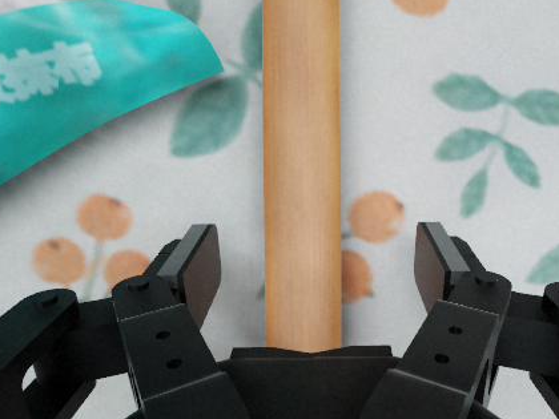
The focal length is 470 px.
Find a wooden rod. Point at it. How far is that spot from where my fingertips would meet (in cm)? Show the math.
Where the fingertips would meet: pixel (317, 249), depth ≈ 15.6 cm
Wooden rod: pixel (312, 36), depth ≈ 15.3 cm
Ahead = object depth - fingertip depth = 15.3 - 15.6 = -0.3 cm
Right of the fingertips ≈ -0.2 cm
Down from the fingertips ≈ -7.0 cm
Total distance = √(ahead² + right² + down²) = √((-0.3)² + (-0.2)² + (-7.0)²) = 7.0 cm
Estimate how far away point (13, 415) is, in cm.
8.6
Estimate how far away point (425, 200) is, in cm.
18.1
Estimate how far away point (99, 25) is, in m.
0.143
